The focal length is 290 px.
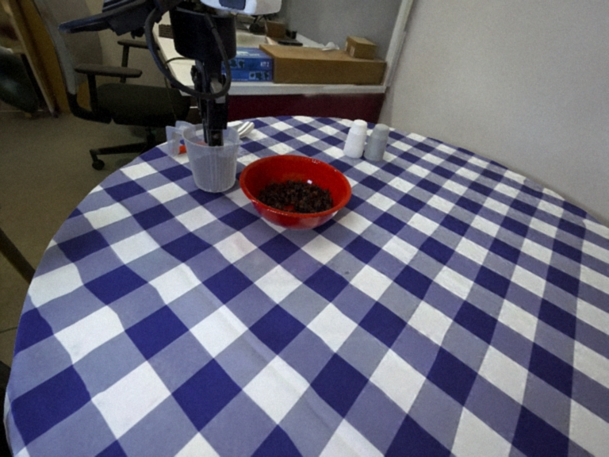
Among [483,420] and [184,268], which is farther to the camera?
[184,268]

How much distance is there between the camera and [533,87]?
741 mm

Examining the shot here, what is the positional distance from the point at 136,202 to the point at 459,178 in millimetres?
617

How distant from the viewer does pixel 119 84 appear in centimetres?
159.0

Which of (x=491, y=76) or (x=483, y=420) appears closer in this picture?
(x=483, y=420)

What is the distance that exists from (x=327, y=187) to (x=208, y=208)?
7.51 inches

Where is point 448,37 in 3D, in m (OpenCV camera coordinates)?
(0.450, -0.597, 0.914)

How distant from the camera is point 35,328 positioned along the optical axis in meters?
0.274

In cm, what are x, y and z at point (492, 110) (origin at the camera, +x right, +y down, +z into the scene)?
(54.0, -33.8, 83.8)

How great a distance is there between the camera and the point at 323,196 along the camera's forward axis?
1.508 feet

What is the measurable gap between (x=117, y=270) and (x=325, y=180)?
0.317 meters

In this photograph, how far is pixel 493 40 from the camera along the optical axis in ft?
2.630

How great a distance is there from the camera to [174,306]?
0.311 metres

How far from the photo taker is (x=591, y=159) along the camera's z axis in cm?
66.8

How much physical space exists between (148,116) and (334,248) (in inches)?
53.27

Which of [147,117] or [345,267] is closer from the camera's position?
[345,267]

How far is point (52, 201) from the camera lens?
1487mm

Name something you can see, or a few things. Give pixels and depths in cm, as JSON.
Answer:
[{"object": "grey shaker", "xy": [373, 155], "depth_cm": 62.5}, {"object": "red bowl", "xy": [284, 169], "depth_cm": 49.0}, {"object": "blue carton", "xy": [236, 75], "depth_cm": 93.4}, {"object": "flat carton", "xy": [335, 65], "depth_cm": 103.9}, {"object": "clear measuring cup", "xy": [219, 172], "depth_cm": 44.4}, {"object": "small carton", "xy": [368, 47], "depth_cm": 109.4}]
